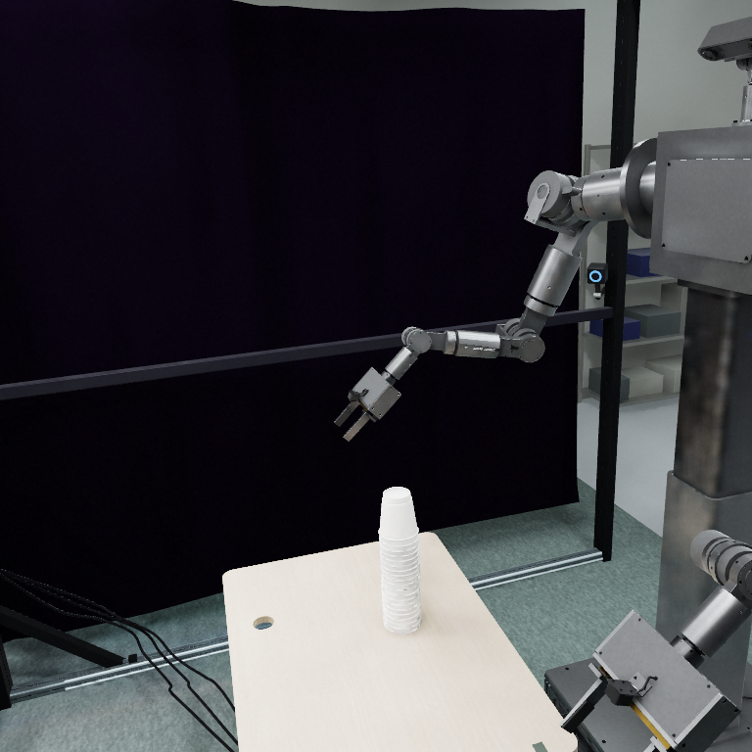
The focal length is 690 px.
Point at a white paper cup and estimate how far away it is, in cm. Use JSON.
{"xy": [391, 526], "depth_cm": 147.4}
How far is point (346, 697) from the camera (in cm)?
137.2
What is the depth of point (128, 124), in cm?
224.0
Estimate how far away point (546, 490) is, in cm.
335.9
